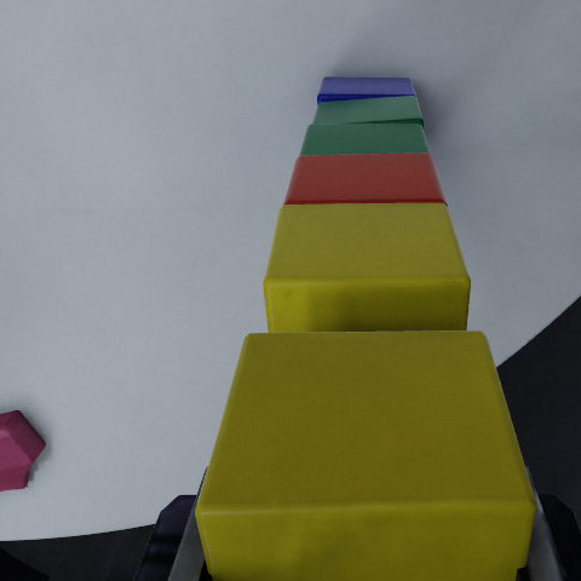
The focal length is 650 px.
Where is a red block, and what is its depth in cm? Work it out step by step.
Pixel: (311, 180)
Edge pixels: (290, 177), (439, 179)
Apparent span = √((439 - 290)² + (179 - 177)²) = 149 px
Actual span ≈ 4.8 cm
Distance = focal length × actual span / apparent span = 650 × 4.8 / 149 = 20.9 cm
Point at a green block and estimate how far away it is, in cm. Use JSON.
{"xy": [338, 110], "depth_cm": 30.0}
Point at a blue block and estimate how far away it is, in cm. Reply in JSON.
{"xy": [333, 88], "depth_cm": 33.0}
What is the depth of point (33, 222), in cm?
40.4
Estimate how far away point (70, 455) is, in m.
0.509
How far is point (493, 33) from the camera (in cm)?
35.0
